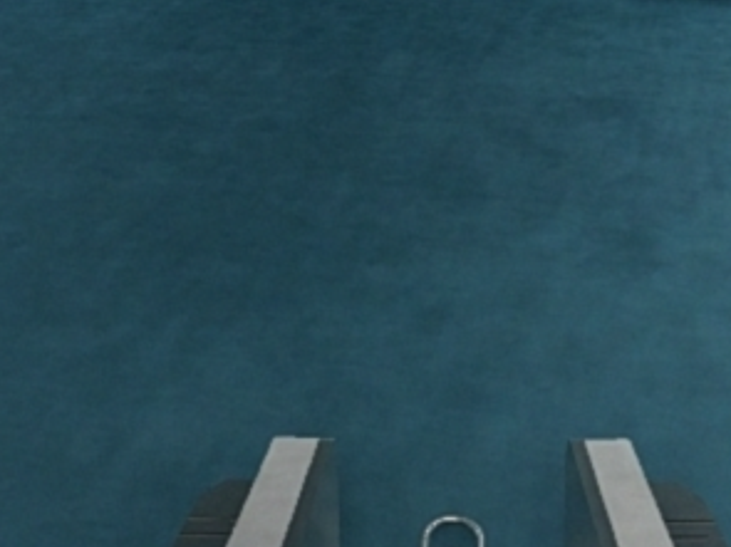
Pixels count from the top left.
[request] Depth ordering question: the surface at (130, 293) in front of the surface at (33, 503) relative to the camera? Format: JSON
[reply] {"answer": false}
[request] Depth to the surface at (479, 528), please. Answer in inches. Format: JSON
[reply] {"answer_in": 6.9}
[request] Which of the surface at (598, 399) and the surface at (534, 261) is at the front, depth-wise? Format: JSON
[reply] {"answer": "surface at (598, 399)"}
[request] The surface at (543, 112) — depth? Answer in inches. Format: JSON
[reply] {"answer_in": 10.6}
[request] Say the depth of the surface at (63, 256). Answer in inches. Format: JSON
[reply] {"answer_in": 9.1}
